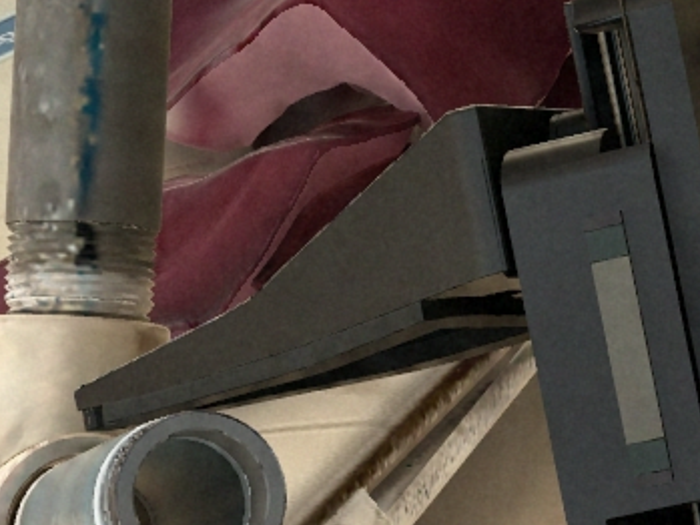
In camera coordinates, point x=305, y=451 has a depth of 117 centimetres.
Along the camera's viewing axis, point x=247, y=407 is 120 centimetres out.
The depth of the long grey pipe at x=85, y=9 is 96 centimetres.
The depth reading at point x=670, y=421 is 84 centimetres.
